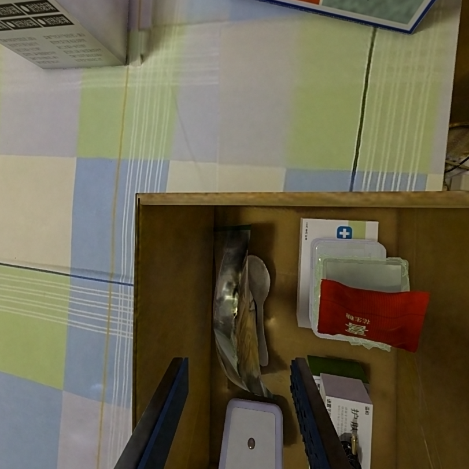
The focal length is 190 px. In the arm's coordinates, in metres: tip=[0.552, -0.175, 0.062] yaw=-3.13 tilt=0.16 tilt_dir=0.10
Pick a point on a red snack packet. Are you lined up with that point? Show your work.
Red snack packet: pixel (386, 311)
Going straight down, the gripper lands at: (259, 288)
Offset right in the picture ≈ 0.091 m
Offset up in the picture ≈ 0.029 m, ignoring height (the point only appears below the landing spot because of the viewpoint)
Picture right, in the arm's axes = (cos(yaw), sin(yaw)) = (cos(-3.13), sin(-3.13)) = (-1.000, -0.012)
Picture up, in the arm's axes = (-sin(yaw), cos(yaw)) = (0.012, -1.000)
Move = offset right × picture right + offset up × picture up = 0.091 × (-1.000, -0.012) + 0.029 × (0.012, -1.000) = (-0.091, -0.030) m
New position = tip + move = (0.552, -0.175) + (-0.091, -0.030) = (0.461, -0.205) m
Length of the move = √((-0.091)² + (-0.030)²) = 0.096 m
Lined up (within 0.02 m)? 0.096 ≥ 0.02, so no
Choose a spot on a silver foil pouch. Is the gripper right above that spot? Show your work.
Silver foil pouch: pixel (226, 315)
Going straight down, the gripper lands at: (259, 288)
Offset right in the picture ≈ -0.022 m
Offset up in the picture ≈ 0.002 m
Picture right, in the arm's axes = (cos(yaw), sin(yaw)) = (cos(-3.13), sin(-3.13)) = (-1.000, -0.012)
Picture up, in the arm's axes = (-sin(yaw), cos(yaw)) = (0.012, -1.000)
Move = offset right × picture right + offset up × picture up = -0.022 × (-1.000, -0.012) + 0.002 × (0.012, -1.000) = (0.022, -0.002) m
New position = tip + move = (0.552, -0.175) + (0.022, -0.002) = (0.574, -0.177) m
Length of the move = √(0.022² + (-0.002)²) = 0.022 m
Lined up (within 0.02 m)? 0.022 ≥ 0.02, so no
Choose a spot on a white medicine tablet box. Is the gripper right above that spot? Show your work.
White medicine tablet box: pixel (307, 235)
Going straight down, the gripper lands at: (259, 288)
Offset right in the picture ≈ 0.052 m
Offset up in the picture ≈ 0.068 m
Picture right, in the arm's axes = (cos(yaw), sin(yaw)) = (cos(-3.13), sin(-3.13)) = (-1.000, -0.012)
Picture up, in the arm's axes = (-sin(yaw), cos(yaw)) = (0.012, -1.000)
Move = offset right × picture right + offset up × picture up = 0.052 × (-1.000, -0.012) + 0.068 × (0.012, -1.000) = (-0.051, -0.069) m
New position = tip + move = (0.552, -0.175) + (-0.051, -0.069) = (0.501, -0.244) m
Length of the move = √((-0.051)² + (-0.069)²) = 0.086 m
Lined up (within 0.02 m)? 0.086 ≥ 0.02, so no
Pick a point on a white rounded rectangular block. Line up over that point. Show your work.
White rounded rectangular block: pixel (259, 440)
Going straight down, the gripper lands at: (259, 288)
Offset right in the picture ≈ 0.005 m
Offset up in the picture ≈ -0.141 m
Picture right, in the arm's axes = (cos(yaw), sin(yaw)) = (cos(-3.13), sin(-3.13)) = (-1.000, -0.012)
Picture up, in the arm's axes = (-sin(yaw), cos(yaw)) = (0.012, -1.000)
Move = offset right × picture right + offset up × picture up = 0.005 × (-1.000, -0.012) + (-0.141) × (0.012, -1.000) = (-0.007, 0.141) m
New position = tip + move = (0.552, -0.175) + (-0.007, 0.141) = (0.545, -0.034) m
Length of the move = √((-0.007)² + 0.141²) = 0.141 m
Lined up to begin with (within 0.02 m)? 0.141 ≥ 0.02, so no
